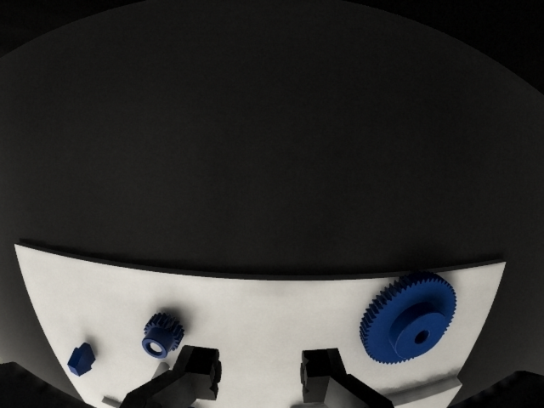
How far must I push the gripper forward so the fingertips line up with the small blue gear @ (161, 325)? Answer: 0.9 in
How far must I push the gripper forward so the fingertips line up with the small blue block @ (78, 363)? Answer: 0.5 in
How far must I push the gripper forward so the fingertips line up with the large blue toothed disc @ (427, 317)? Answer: 0.4 in
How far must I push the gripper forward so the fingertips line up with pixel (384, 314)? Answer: 0.8 in
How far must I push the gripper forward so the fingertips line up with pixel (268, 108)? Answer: 1.5 in
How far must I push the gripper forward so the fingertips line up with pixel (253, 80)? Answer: 1.5 in
